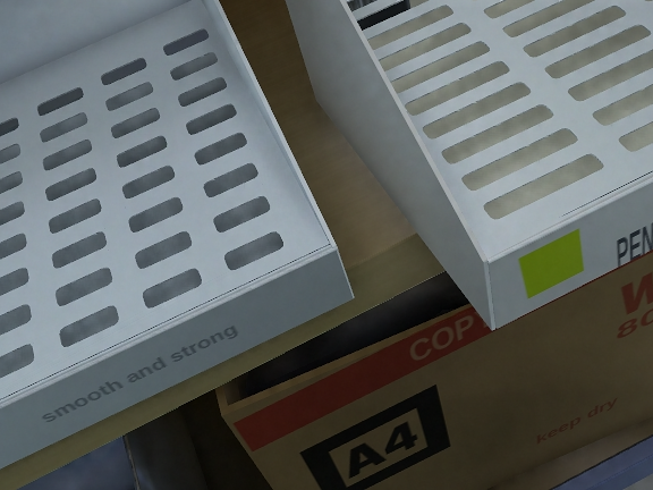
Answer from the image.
camera to pixel column 628, row 455 distance pls
Options: 0.23m | 0.45m
0.45m

Give me the depth of pixel column 502, row 337.
Options: 0.18m | 0.67m | 0.34m
0.34m

Length of the straight line joining pixel column 502, row 337 and pixel column 3, row 419?
Options: 0.24m | 0.40m | 0.67m | 1.12m
0.24m

